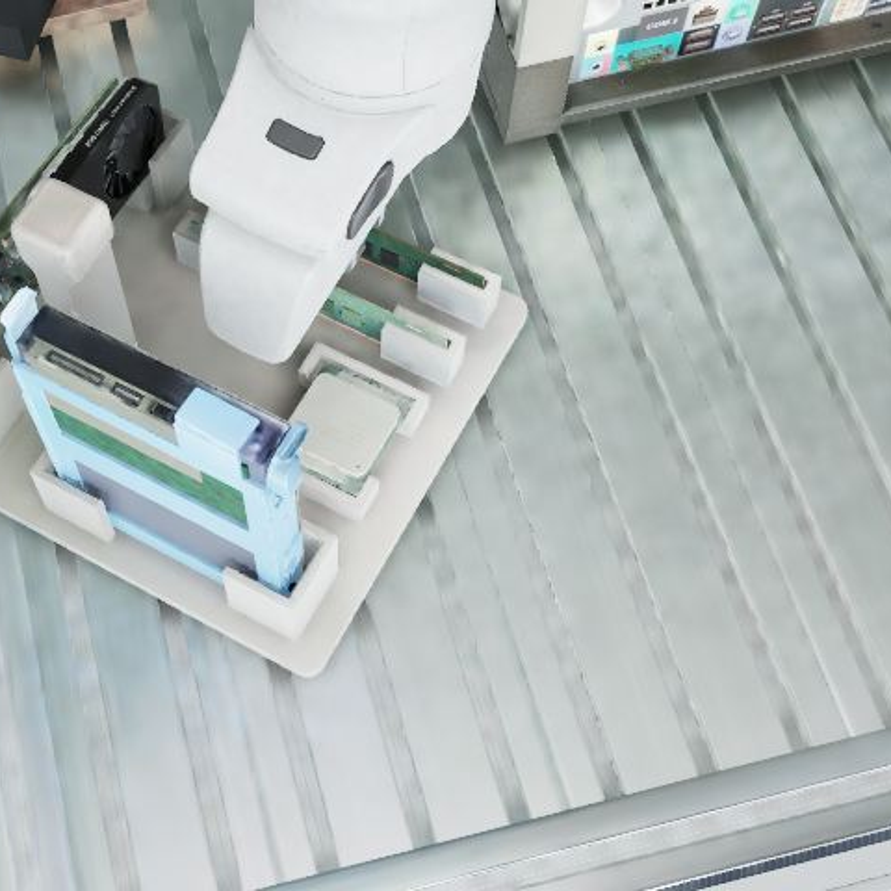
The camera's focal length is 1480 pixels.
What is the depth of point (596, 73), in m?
0.73
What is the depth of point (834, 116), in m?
0.74
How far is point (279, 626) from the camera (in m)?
0.62
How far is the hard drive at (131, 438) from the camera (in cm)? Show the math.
Physical size ≈ 11.8 cm
Edge pixels: (18, 383), (300, 521)
Size in pixels = √((300 − 18)² + (521 − 383)²) = 314 px
Distance = focal length × physical size ÷ size in pixels = 1480 × 11.8 ÷ 314 = 55.6 cm
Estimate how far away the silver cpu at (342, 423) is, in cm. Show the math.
Physical size ≈ 5.1 cm
Edge pixels: (312, 475), (368, 382)
Size in pixels = √((368 − 312)² + (475 − 382)²) = 109 px
Distance = focal length × physical size ÷ size in pixels = 1480 × 5.1 ÷ 109 = 69.2 cm
